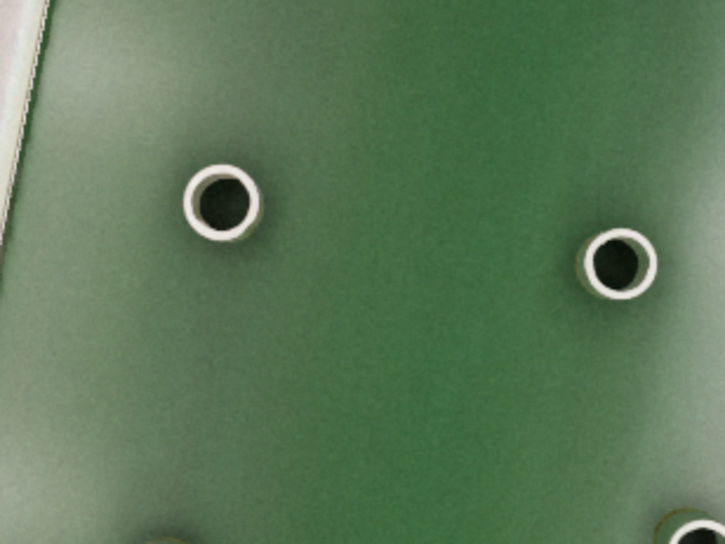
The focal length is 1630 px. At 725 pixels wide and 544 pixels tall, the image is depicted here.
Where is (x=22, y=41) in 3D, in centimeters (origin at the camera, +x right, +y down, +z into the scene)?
(-12.0, -8.2, 56.7)

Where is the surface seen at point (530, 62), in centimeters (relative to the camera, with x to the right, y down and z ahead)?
(5.8, -7.3, 57.9)

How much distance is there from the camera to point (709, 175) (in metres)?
0.576

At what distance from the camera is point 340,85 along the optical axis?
58.1 cm

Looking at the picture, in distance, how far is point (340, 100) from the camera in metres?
0.581

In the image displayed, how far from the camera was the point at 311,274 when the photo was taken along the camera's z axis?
1.904 ft

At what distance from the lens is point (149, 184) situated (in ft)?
1.908

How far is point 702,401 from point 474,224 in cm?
9.7

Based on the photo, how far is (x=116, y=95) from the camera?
581 millimetres

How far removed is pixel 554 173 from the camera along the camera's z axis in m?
0.578

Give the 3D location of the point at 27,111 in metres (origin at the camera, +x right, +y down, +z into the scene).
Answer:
(-0.119, -0.057, 0.571)

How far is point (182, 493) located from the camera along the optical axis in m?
0.581

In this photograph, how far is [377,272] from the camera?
580 mm
